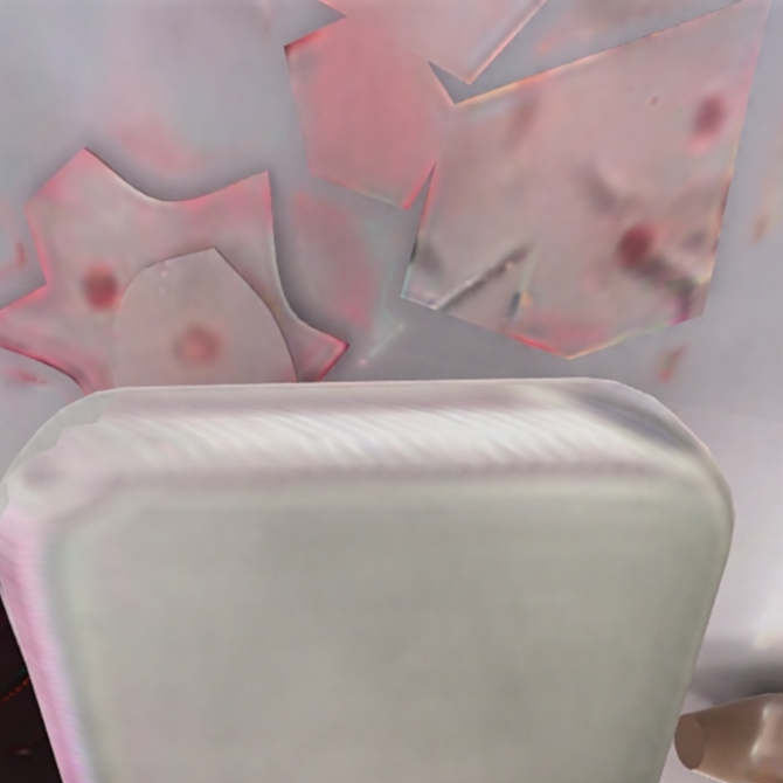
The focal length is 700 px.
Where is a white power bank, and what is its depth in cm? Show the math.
Pixel: (278, 716)
Edges: (18, 637), (703, 637)
Apparent span = 703 - 18 = 685 px
Real span ~ 6.6 cm
Depth = focal length * real span / apparent span = 700 * 6.6 / 685 = 6.7 cm
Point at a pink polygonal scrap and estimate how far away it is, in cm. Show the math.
Pixel: (396, 134)
Edges: (291, 82), (442, 136)
Apparent span = sqrt((442 - 291)**2 + (136 - 82)**2) = 160 px
Real span ~ 2.6 cm
Depth = focal length * real span / apparent span = 700 * 2.6 / 160 = 11.4 cm
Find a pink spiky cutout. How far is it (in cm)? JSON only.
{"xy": [228, 311], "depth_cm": 13.0}
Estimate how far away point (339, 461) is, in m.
0.061
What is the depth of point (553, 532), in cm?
6.1
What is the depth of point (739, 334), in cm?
13.6
